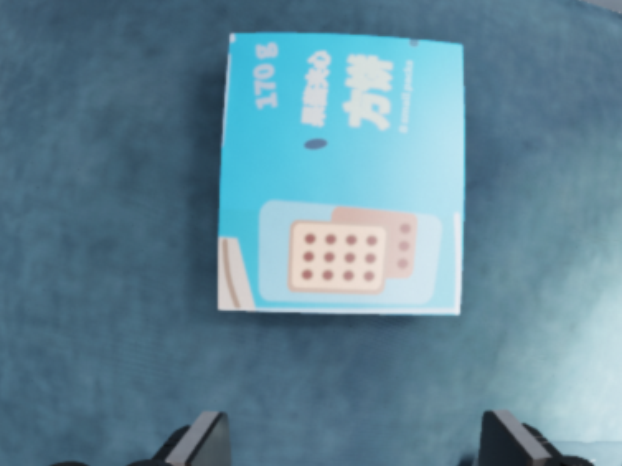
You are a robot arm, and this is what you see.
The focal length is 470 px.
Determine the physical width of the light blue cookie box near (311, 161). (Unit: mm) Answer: 138 millimeters
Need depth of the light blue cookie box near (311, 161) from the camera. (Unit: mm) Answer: 256 millimeters
